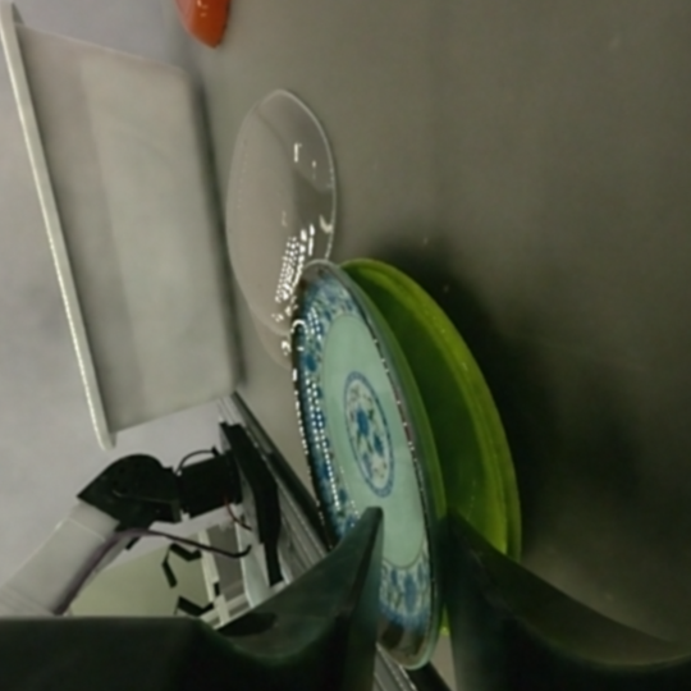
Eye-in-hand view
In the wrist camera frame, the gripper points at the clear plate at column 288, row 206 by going up.
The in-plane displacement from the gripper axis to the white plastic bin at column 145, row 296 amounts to 27.2 cm to the left and 6.3 cm down.
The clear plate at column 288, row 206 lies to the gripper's left.
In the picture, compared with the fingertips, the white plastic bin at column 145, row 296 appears higher.
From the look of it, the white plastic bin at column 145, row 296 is 39.8 cm from the camera.
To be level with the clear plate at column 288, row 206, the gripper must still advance 12.9 cm.
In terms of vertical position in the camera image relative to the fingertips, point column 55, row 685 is further down.
